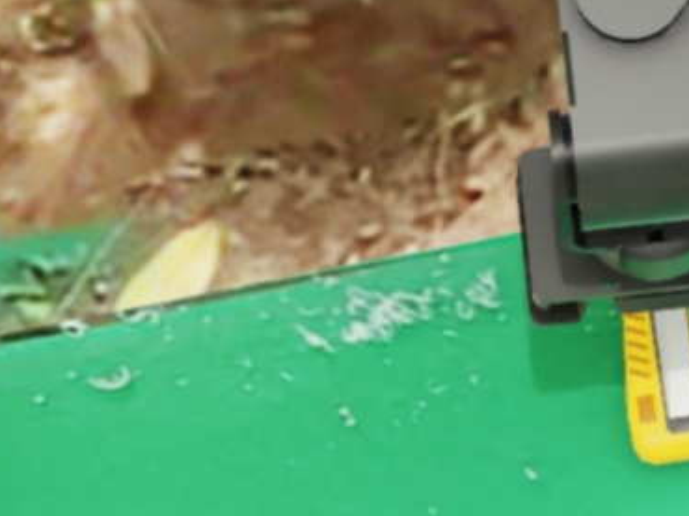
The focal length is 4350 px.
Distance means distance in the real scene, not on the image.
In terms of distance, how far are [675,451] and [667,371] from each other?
1.38 inches

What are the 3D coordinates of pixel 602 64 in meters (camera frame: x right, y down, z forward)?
(0.099, -0.074, 1.671)

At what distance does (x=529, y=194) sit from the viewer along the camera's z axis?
177.6cm

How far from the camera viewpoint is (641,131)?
1.665 m

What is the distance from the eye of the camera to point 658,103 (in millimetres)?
1666

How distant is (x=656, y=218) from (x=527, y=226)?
10.0cm

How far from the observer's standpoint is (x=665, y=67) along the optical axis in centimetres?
166.9

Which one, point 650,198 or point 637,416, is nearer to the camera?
point 650,198

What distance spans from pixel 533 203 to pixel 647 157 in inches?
4.65

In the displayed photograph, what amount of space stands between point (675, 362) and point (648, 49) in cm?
23.8

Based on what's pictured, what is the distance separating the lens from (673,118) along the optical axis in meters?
1.665

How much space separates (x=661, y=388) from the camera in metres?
1.869

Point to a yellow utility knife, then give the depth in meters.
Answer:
(667,366), 1.872 meters

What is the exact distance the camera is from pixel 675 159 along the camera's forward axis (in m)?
1.664

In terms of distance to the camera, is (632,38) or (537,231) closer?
(632,38)

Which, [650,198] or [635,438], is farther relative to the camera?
[635,438]

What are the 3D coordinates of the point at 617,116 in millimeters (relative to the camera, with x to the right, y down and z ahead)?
(104, -54, 1667)

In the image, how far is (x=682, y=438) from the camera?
1.863 meters
